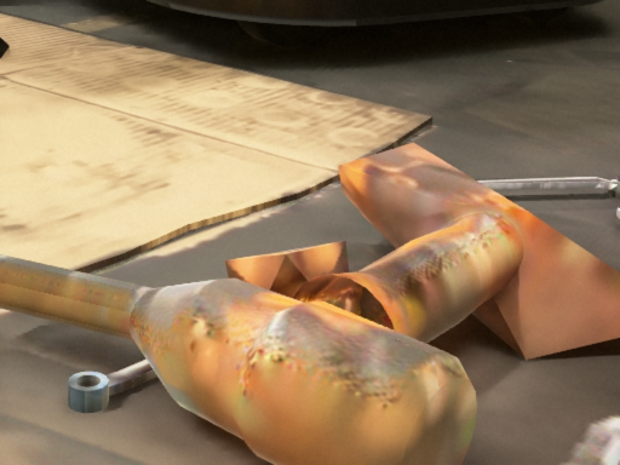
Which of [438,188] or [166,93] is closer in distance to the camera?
[438,188]

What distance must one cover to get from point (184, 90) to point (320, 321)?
527mm

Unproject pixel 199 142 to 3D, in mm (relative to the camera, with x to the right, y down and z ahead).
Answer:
(-75, -61, 780)

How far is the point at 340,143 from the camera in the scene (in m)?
0.798

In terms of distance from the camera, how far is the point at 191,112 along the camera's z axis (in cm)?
84.6

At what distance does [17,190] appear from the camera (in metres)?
0.668

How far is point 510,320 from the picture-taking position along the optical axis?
1.723 feet

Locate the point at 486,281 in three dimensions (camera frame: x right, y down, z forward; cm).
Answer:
(7.7, 2.1, 50.5)

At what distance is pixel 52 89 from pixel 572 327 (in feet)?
1.637

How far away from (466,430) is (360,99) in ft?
1.747

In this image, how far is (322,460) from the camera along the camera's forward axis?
1.264 ft

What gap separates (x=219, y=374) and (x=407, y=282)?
0.305 feet

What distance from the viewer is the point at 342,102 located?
0.898 meters

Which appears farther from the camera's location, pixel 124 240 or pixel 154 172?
pixel 154 172

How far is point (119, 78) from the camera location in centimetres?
92.2

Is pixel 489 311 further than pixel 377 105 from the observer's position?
No

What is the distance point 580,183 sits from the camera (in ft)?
2.409
